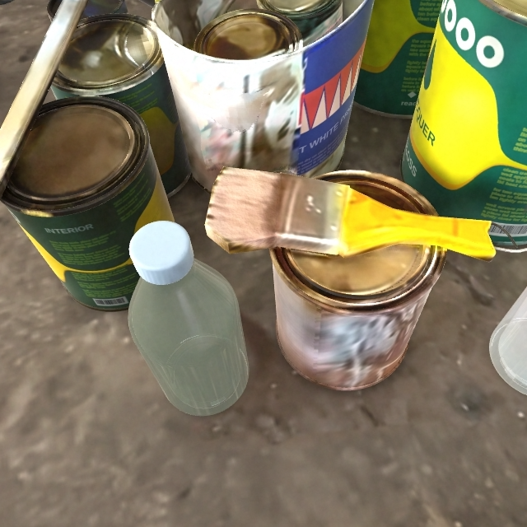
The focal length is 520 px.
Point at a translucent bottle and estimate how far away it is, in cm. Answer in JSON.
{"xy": [205, 326], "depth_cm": 29.4}
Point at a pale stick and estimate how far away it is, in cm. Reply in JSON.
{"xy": [29, 93], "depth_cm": 36.6}
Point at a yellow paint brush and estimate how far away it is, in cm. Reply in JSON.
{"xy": [242, 219], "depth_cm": 31.0}
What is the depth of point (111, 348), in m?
0.424
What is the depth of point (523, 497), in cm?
35.1
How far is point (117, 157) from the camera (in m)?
0.359
